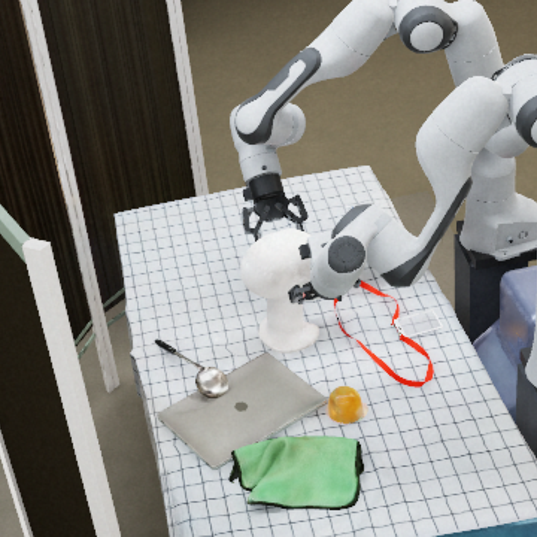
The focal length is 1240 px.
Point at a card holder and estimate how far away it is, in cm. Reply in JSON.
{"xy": [421, 322], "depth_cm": 278.3}
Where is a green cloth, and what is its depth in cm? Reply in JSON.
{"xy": [324, 475], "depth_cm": 244.3}
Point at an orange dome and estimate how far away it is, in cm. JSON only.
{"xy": [337, 406], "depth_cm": 255.7}
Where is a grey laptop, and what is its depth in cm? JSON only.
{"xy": [237, 418], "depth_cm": 261.0}
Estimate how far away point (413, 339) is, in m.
2.757
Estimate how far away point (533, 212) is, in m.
2.910
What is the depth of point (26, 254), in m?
1.434
